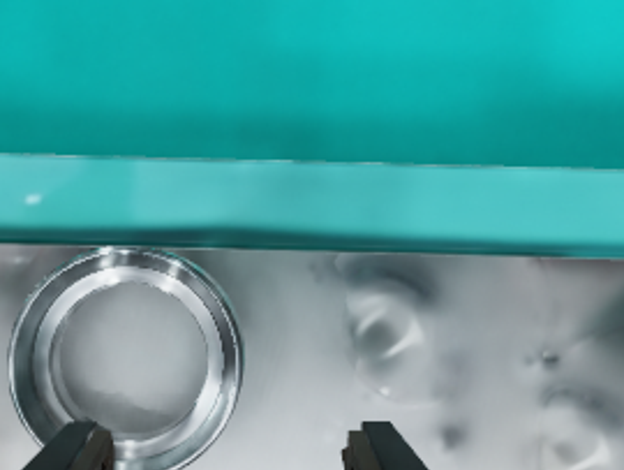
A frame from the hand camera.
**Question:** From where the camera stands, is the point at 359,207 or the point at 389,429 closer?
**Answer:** The point at 389,429.

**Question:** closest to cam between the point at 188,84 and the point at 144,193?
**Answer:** The point at 144,193.

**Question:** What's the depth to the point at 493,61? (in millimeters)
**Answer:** Around 354mm.

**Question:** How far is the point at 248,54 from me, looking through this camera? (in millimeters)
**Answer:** Around 348mm.

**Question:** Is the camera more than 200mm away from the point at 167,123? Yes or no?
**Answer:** Yes.

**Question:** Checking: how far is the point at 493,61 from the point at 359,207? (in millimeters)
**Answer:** Around 153mm.

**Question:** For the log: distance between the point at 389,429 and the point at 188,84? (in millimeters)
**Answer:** Around 230mm.

